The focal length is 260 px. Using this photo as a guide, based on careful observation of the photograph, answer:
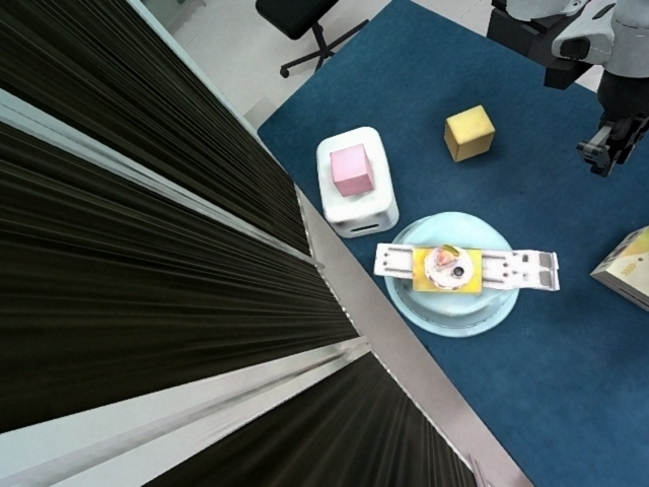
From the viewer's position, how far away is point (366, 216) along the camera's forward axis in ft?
1.807

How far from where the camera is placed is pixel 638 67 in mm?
253

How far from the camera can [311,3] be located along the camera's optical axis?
1307mm

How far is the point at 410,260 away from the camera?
472 millimetres

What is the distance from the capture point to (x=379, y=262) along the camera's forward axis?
1.607ft

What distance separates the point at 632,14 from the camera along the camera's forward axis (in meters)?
0.234

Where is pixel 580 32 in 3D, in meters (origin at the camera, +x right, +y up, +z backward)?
(0.272, 0.224, -0.282)

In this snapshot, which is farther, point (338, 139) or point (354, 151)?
point (338, 139)

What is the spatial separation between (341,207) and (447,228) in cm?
21.4

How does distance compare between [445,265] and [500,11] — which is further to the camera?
[500,11]

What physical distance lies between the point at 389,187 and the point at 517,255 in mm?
252

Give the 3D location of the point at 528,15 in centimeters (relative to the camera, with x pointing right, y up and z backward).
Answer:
(47.7, 53.2, -61.8)

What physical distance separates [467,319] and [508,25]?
0.742 metres

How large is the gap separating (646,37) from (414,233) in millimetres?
333

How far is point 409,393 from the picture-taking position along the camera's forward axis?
42.46 inches

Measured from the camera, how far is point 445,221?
1.592 feet

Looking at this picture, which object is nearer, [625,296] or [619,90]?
[619,90]
